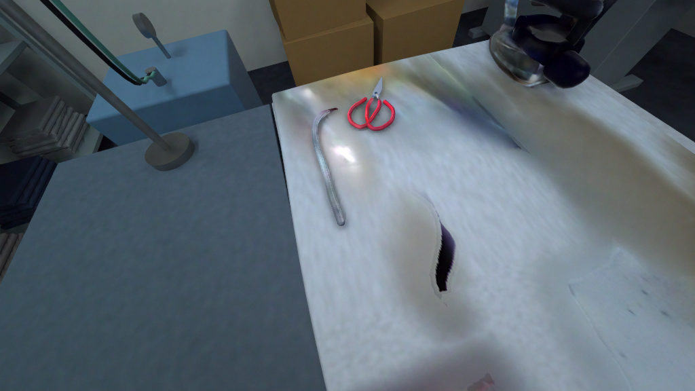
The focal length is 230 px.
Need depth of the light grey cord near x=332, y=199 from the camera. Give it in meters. ~0.368 m
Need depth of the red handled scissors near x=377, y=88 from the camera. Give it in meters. ~0.509 m
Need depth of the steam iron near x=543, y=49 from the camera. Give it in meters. ~0.427 m
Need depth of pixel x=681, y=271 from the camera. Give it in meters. ~0.282 m
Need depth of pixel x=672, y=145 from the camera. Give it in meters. ~0.372 m
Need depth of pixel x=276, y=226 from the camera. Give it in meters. ~0.374 m
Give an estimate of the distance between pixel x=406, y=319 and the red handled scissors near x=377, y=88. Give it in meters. ~0.449 m
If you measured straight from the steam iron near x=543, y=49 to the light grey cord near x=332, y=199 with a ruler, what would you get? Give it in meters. ~0.480 m
